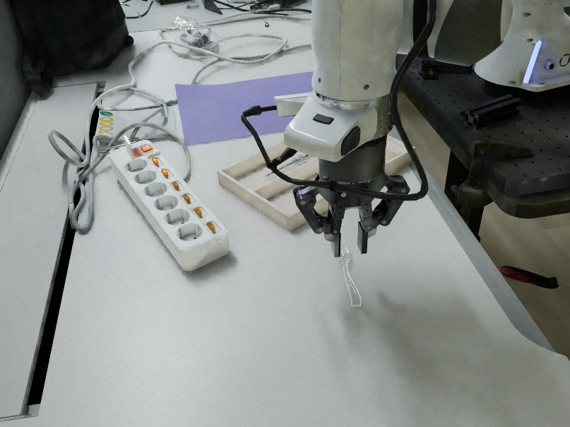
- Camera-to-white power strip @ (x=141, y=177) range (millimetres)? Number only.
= 942
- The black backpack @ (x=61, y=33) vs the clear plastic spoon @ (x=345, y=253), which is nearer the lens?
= clear plastic spoon
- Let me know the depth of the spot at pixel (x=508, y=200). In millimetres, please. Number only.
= 894
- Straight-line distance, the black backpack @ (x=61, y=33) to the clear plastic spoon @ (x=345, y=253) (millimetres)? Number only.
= 929
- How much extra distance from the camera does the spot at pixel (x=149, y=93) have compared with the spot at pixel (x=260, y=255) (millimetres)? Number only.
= 435
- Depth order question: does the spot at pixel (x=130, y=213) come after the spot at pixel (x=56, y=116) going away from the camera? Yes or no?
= no
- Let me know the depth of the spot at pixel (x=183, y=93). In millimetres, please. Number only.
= 1274
